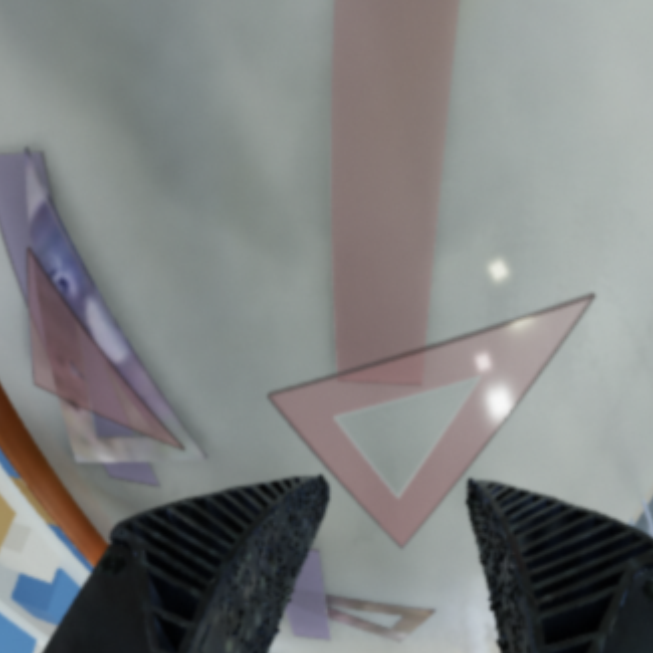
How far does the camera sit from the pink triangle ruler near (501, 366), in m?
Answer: 0.098 meters
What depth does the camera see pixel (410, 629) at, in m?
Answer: 0.328 meters
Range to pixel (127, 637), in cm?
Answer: 6.7 centimeters
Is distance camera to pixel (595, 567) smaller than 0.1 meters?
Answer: Yes
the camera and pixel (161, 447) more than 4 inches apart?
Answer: Yes
